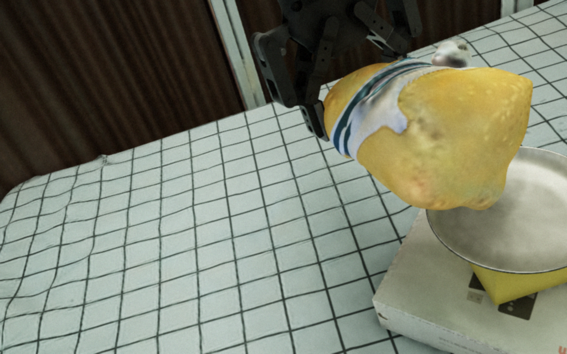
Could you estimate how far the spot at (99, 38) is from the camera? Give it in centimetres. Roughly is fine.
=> 82 cm.
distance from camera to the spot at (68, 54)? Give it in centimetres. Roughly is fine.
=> 81 cm.
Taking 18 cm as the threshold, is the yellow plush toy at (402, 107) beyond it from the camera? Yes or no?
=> Yes.
